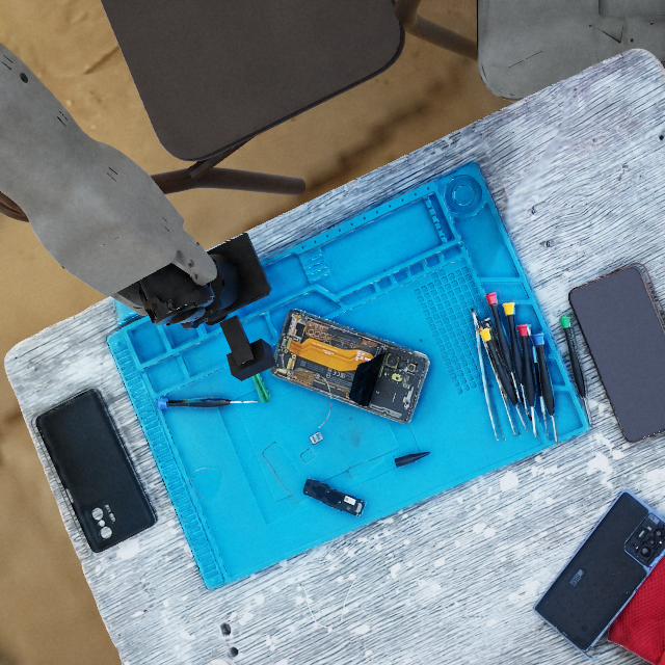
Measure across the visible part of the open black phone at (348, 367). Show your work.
Real size ≈ 7.8 cm
Endpoints: (337, 399), (361, 331)
Size in the image = √((361 − 337)² + (399 − 331)²) = 72 px
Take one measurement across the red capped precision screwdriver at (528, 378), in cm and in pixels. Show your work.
Real size ≈ 11.2 cm
Endpoints: (523, 324), (533, 432)
Size in the image = √((533 − 523)² + (432 − 324)²) = 108 px
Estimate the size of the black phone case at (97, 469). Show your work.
Real size ≈ 17.0 cm
Endpoints: (66, 401), (129, 539)
Size in the image = √((129 − 66)² + (539 − 401)²) = 152 px
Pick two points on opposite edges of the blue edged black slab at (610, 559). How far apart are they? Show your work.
Real size ≈ 16.1 cm
Endpoints: (555, 627), (653, 509)
Size in the image = √((653 − 555)² + (627 − 509)²) = 153 px
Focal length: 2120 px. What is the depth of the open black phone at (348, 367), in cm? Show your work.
Distance = focal length × real size / size in the image = 2120 × 7.8 / 72 = 229.7 cm
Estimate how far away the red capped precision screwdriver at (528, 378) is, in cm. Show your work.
Distance = focal length × real size / size in the image = 2120 × 11.2 / 108 = 219.9 cm
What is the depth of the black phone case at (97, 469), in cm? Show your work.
Distance = focal length × real size / size in the image = 2120 × 17.0 / 152 = 237.1 cm
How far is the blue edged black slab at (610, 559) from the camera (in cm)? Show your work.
Distance = focal length × real size / size in the image = 2120 × 16.1 / 153 = 223.1 cm
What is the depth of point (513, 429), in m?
2.203
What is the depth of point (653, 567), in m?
2.160
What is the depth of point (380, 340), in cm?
224.4
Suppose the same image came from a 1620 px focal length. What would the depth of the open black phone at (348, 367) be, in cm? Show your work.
Distance = focal length × real size / size in the image = 1620 × 7.8 / 72 = 175.5 cm
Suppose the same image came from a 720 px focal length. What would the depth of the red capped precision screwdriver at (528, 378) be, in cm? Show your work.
Distance = focal length × real size / size in the image = 720 × 11.2 / 108 = 74.7 cm
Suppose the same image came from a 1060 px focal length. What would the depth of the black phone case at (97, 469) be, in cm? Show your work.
Distance = focal length × real size / size in the image = 1060 × 17.0 / 152 = 118.6 cm
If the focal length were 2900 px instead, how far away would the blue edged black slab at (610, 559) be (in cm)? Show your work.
Distance = focal length × real size / size in the image = 2900 × 16.1 / 153 = 305.2 cm
